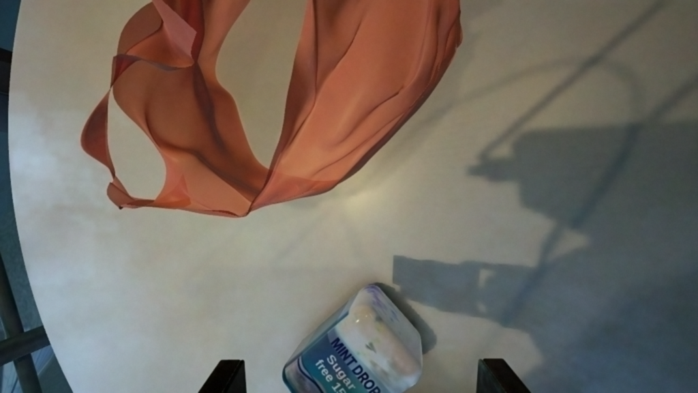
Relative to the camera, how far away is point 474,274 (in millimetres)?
157

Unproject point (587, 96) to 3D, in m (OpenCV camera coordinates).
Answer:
(0.145, -0.061, 0.133)

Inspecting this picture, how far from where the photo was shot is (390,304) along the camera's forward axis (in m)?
0.163

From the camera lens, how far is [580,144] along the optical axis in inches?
5.33

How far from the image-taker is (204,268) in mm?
234

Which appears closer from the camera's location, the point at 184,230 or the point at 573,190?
the point at 573,190

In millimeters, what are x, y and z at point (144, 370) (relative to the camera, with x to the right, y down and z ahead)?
(-256, 217, 274)

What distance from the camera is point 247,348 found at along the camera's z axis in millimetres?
223

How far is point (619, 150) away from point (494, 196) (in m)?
0.070

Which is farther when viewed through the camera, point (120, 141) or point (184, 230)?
point (120, 141)

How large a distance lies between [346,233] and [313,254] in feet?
0.121

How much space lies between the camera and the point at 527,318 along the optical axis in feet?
0.489

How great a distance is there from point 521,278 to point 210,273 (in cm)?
27.6

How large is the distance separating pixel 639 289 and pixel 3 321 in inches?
51.86

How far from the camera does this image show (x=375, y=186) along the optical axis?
175 mm

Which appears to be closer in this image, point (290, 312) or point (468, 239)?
point (468, 239)

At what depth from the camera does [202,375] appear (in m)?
0.244
